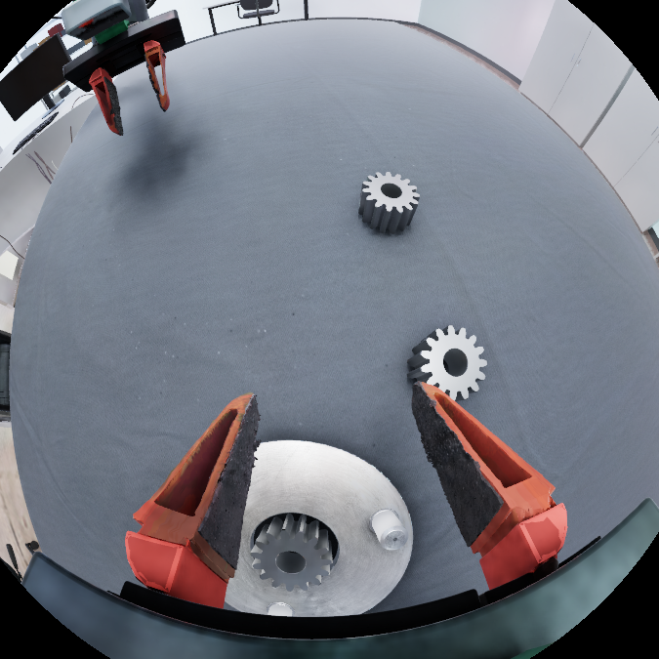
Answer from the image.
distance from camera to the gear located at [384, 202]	17 centimeters
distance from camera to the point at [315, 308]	17 centimeters
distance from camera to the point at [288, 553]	13 centimeters
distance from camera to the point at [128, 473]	14 centimeters
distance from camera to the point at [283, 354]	16 centimeters
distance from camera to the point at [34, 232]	20 centimeters
